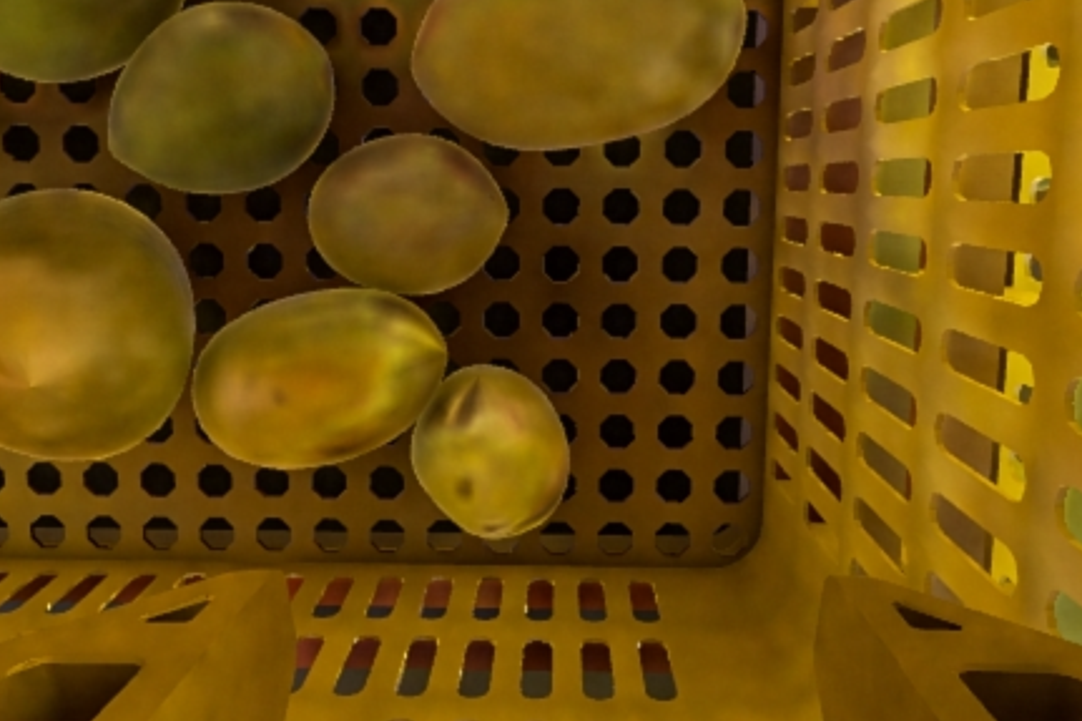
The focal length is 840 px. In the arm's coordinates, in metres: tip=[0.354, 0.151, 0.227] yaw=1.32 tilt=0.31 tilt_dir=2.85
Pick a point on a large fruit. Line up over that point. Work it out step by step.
Large fruit: at (81, 373)
Where the gripper would land: (557, 313)
Offset right in the image: about -0.119 m
Offset up in the image: about 0.000 m
Image right, in the arm's axes = (cos(yaw), sin(yaw)) = (cos(1.32), sin(1.32)) = (0.248, 0.969)
Image up, in the arm's axes = (-sin(yaw), cos(yaw)) = (-0.969, 0.248)
Move = offset right * image right + offset up * image up = -0.119 * (0.248, 0.969) + 0.000 * (-0.969, 0.248) = (-0.030, -0.115) m
Goal = tip + move = (0.354, 0.151) + (-0.030, -0.115) = (0.324, 0.036) m
Distance to move = sqrt((-0.030)^2 + (-0.115)^2) = 0.119 m
Lined up already (within 0.02 m)? 0.119 >= 0.02, so no
